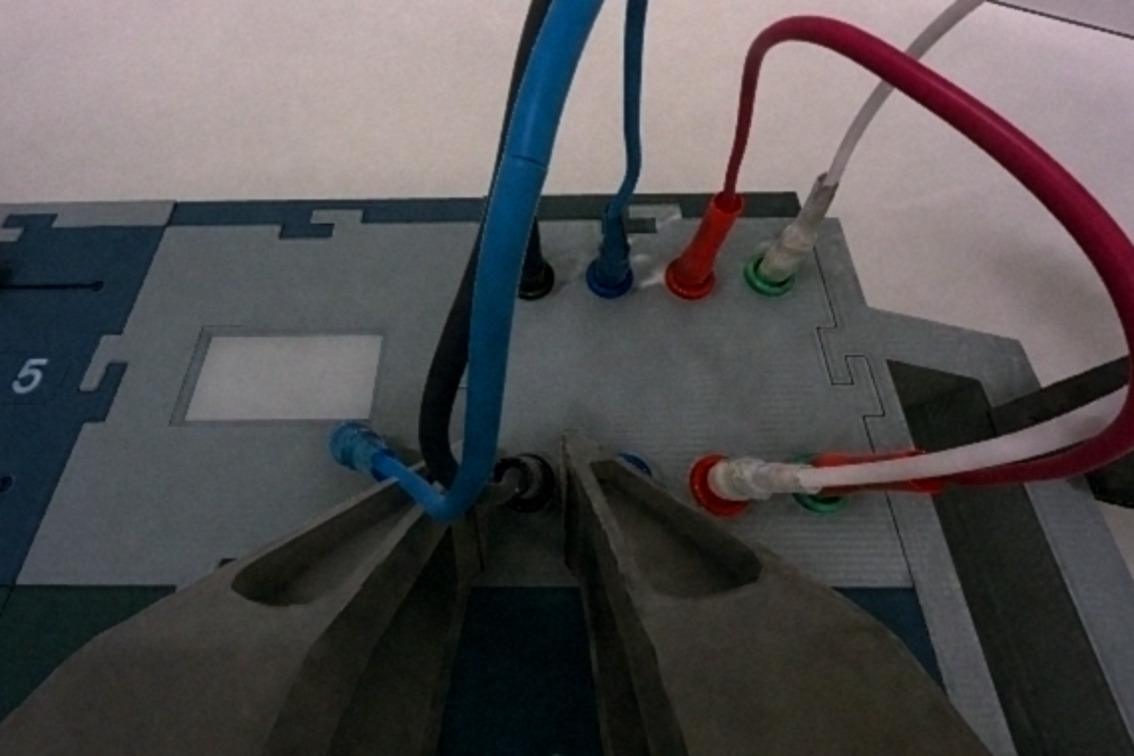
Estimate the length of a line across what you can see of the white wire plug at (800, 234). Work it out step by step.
Real size ≈ 3.1 cm
Edges: (769, 281), (835, 181)
Size in the image = √((835 − 769)² + (281 − 181)²) = 120 px
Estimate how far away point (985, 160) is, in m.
0.251
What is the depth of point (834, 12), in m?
0.307
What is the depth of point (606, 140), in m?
0.265
